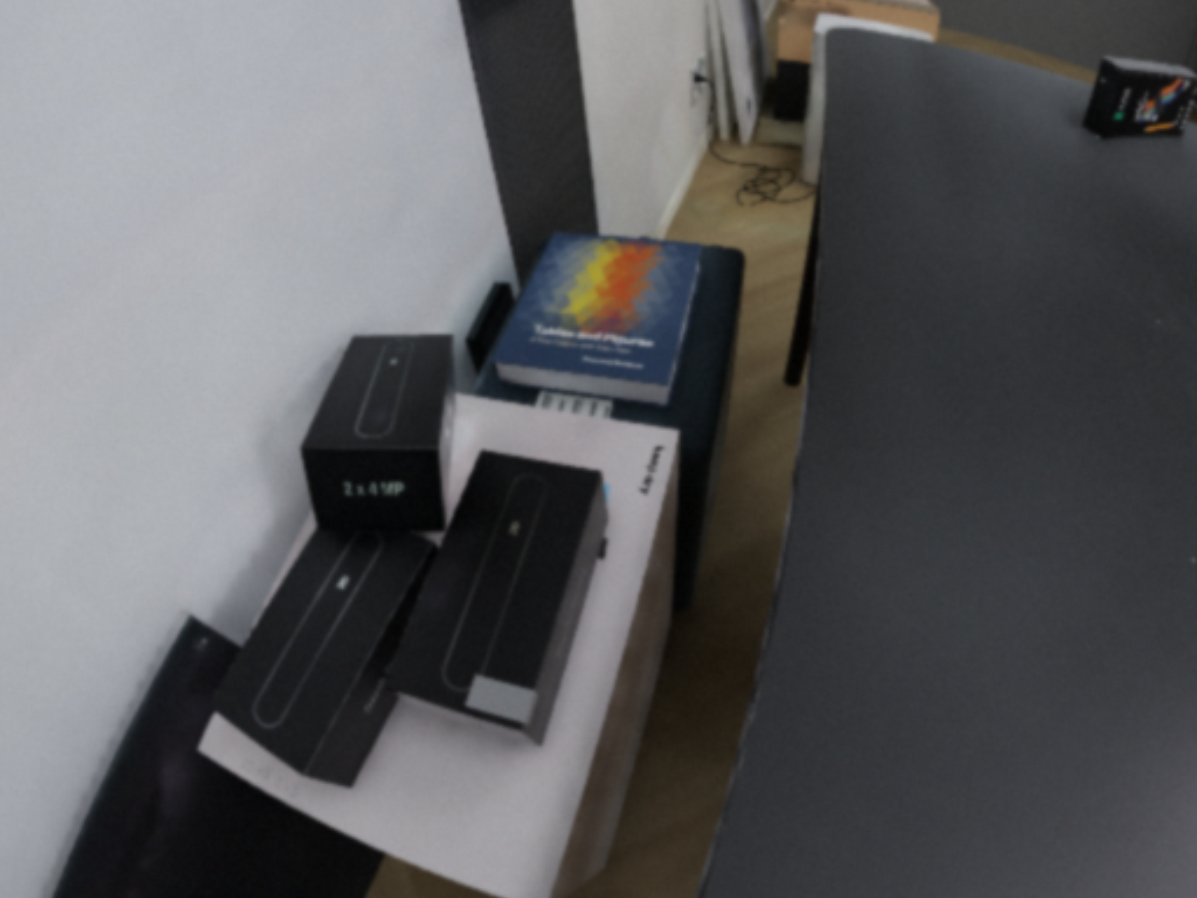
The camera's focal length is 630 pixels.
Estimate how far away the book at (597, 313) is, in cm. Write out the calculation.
Physical size: about 20.8 cm
Opposite edges: (519, 302), (689, 327)
Apparent size = sqrt((689 - 519)^2 + (327 - 302)^2) = 172 px
Depth = focal length * physical size / apparent size = 630 * 20.8 / 172 = 76.2 cm
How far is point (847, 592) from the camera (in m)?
0.257
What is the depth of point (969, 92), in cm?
59.5
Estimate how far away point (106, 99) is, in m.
0.279
